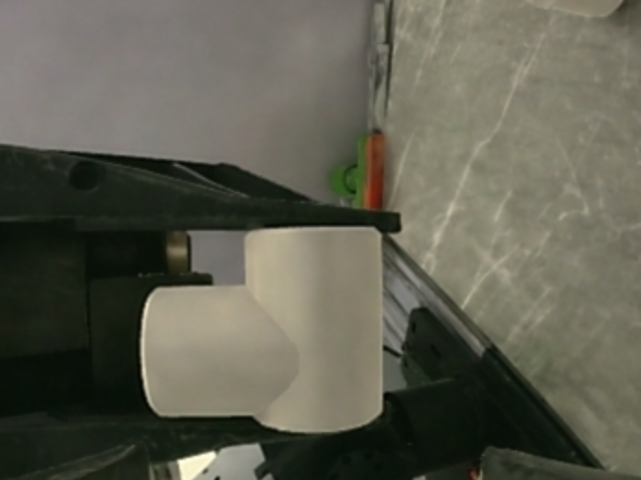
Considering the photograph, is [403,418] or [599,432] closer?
[599,432]

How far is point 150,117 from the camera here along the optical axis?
0.494m

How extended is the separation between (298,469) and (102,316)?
166mm

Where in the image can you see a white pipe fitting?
[259,368]

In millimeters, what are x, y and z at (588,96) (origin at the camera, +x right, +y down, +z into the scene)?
(140, -76, 261)

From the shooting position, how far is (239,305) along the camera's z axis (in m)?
0.126

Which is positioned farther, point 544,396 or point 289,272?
point 544,396

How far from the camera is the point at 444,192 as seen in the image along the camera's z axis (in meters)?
0.407

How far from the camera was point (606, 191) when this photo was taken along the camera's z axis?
0.256 metres

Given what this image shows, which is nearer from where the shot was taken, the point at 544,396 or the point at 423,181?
the point at 544,396

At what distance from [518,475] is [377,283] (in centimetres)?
5.9

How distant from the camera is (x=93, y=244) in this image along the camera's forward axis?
0.569ft

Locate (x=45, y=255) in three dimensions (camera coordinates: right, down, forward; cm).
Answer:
(-8.1, 0.4, 14.9)

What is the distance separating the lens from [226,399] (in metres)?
0.123

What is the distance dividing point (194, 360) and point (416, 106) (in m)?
0.356

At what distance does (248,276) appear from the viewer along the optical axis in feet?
0.432

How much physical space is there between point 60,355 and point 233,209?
0.081 meters

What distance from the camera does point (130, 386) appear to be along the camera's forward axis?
0.170 m
